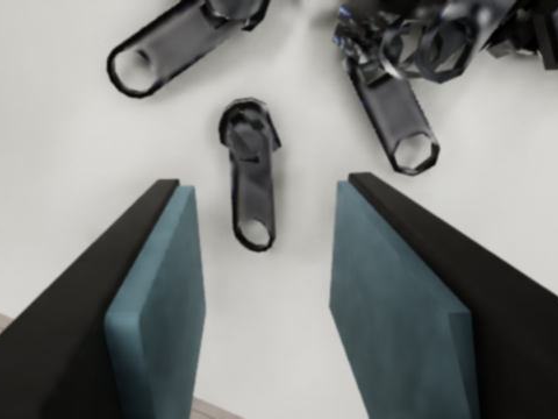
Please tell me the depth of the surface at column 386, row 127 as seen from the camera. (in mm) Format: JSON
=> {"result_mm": 76}
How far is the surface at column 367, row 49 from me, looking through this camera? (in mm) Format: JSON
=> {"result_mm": 62}
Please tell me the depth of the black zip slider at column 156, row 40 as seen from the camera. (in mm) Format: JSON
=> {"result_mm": 64}
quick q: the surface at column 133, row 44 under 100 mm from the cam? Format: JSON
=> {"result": true}
